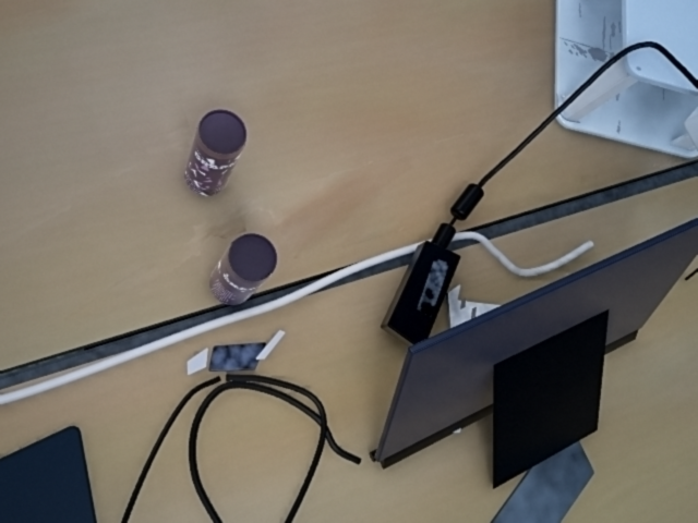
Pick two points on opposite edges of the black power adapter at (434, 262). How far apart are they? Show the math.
Real size ~ 5.2 cm
Edges: (414, 253), (454, 271)
Size in the image = sqrt((454 - 414)**2 + (271 - 253)**2) = 44 px
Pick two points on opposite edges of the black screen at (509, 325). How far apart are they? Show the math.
Real size ~ 20.3 cm
Edges: (449, 291), (601, 378)
Size in the image = sqrt((601 - 449)**2 + (378 - 291)**2) = 175 px
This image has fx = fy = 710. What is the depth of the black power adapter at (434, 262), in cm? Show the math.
Depth = focal length * real size / size in the image = 710 * 5.2 / 44 = 83.9 cm
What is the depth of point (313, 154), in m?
0.857
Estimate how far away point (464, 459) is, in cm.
83.0
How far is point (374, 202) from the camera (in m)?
0.868
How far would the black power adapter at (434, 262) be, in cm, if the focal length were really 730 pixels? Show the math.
Depth = focal length * real size / size in the image = 730 * 5.2 / 44 = 86.3 cm
